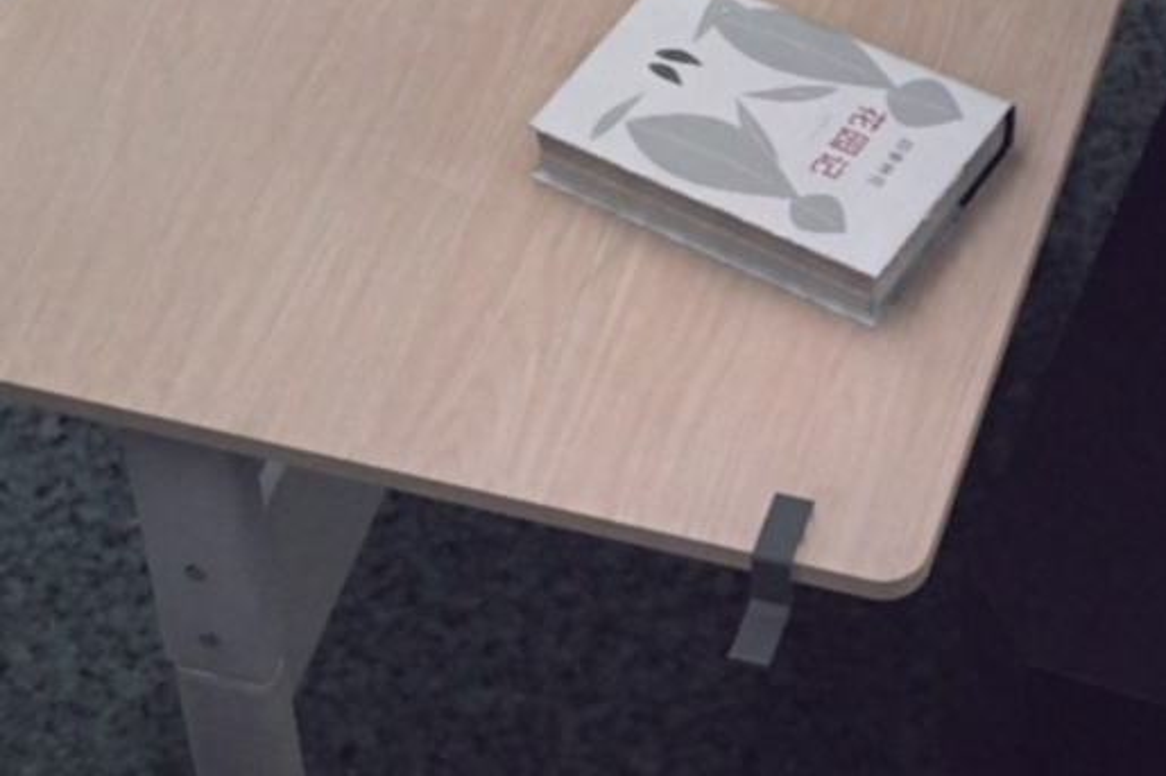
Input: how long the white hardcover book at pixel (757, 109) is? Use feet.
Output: 0.7 ft
